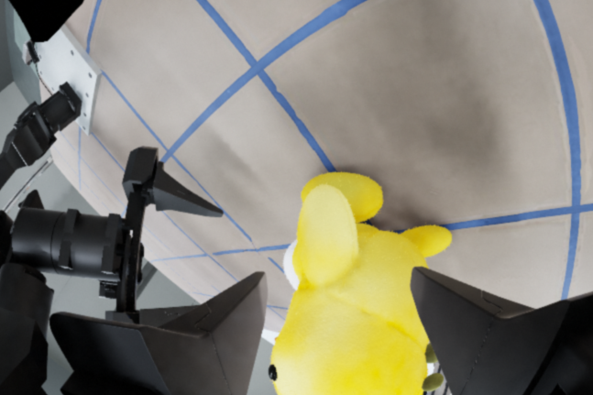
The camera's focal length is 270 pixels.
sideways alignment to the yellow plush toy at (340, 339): right 0.5 cm
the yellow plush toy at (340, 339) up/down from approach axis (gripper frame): down 5.7 cm
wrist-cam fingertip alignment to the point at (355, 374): right 1.3 cm and down 6.9 cm
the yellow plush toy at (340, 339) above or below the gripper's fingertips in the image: below
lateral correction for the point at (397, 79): right
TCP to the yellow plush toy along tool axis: 2.9 cm
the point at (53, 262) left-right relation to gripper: left
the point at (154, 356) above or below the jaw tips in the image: below
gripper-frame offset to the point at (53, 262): left 22.6 cm, down 1.7 cm and forward 4.1 cm
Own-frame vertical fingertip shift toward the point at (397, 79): up
